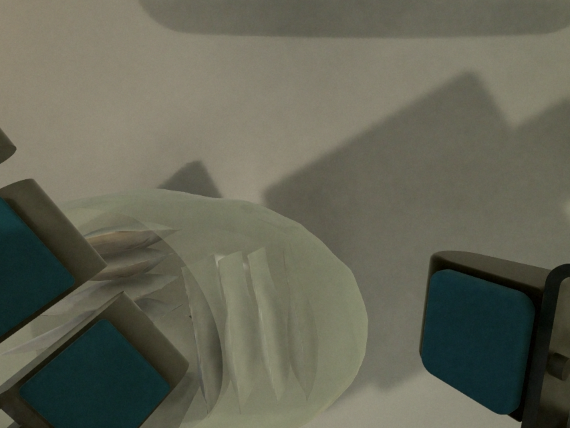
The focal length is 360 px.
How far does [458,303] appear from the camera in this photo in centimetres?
6.5

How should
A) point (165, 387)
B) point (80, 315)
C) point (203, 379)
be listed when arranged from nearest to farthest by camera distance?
point (165, 387)
point (203, 379)
point (80, 315)

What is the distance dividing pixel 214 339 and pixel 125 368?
77mm

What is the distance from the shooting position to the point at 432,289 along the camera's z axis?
0.069 meters

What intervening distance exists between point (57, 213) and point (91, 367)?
3.3cm

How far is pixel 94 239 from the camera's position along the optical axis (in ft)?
0.454

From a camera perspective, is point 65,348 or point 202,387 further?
point 202,387

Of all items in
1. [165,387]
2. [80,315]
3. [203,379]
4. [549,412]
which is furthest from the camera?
[80,315]

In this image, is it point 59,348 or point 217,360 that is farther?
point 217,360

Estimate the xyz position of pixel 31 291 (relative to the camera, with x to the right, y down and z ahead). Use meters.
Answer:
(-0.048, 0.015, 0.070)

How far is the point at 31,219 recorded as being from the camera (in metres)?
0.074

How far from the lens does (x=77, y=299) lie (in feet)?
0.477

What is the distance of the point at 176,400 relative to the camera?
15.7 cm

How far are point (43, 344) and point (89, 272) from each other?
0.281 feet

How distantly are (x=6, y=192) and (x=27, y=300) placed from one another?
0.022 metres

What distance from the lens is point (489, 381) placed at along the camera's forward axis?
60mm

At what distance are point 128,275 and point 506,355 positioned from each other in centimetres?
15.0

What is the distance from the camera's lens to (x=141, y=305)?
0.165 m

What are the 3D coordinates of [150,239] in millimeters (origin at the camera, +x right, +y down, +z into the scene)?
(-62, 12, 168)

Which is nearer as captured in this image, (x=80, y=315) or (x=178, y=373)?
(x=178, y=373)

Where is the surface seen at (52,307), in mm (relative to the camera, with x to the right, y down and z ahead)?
(-88, 36, 139)

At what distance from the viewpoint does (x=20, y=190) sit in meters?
0.075
